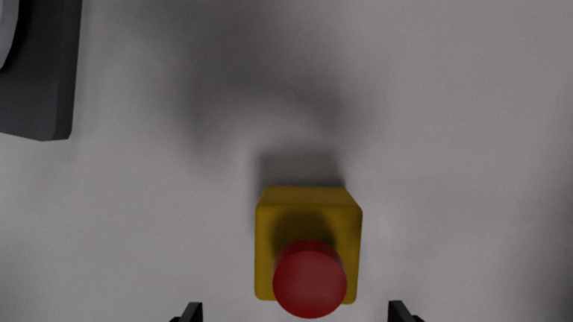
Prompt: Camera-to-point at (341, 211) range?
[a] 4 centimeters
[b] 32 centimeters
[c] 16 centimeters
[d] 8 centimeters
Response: c

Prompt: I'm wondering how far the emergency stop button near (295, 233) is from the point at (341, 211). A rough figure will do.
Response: 3 centimeters

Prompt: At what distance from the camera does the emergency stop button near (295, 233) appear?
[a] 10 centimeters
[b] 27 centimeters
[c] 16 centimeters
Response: c

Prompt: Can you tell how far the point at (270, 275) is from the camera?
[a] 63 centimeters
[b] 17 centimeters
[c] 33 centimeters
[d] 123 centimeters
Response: b

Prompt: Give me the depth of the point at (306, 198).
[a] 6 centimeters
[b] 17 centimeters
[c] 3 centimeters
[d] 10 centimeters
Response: b

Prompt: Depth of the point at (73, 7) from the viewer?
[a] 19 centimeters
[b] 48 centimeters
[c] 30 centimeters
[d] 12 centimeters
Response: a

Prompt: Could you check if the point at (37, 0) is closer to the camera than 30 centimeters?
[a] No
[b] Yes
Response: b

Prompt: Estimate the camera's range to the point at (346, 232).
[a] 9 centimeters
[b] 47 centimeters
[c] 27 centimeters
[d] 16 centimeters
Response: d

